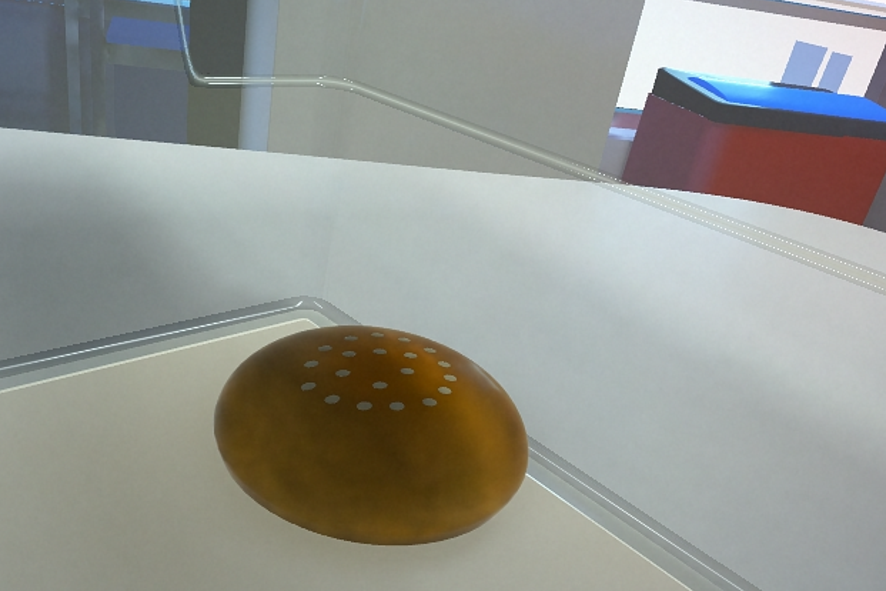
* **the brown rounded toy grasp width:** 7 cm
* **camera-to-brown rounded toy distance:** 15 cm
